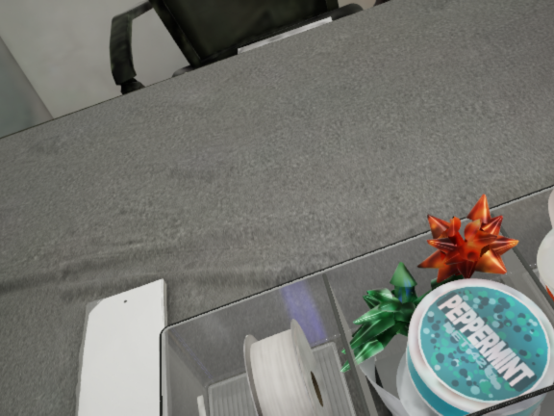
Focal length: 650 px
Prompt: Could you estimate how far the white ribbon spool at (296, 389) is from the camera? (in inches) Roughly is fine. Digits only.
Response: 13

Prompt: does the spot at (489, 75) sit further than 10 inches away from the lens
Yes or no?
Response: yes

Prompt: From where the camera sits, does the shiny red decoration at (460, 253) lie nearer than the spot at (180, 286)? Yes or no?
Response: yes

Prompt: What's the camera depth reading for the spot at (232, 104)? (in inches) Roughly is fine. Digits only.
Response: 29

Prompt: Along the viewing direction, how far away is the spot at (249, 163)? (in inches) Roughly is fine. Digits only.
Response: 25

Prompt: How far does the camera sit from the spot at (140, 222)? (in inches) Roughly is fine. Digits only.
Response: 24

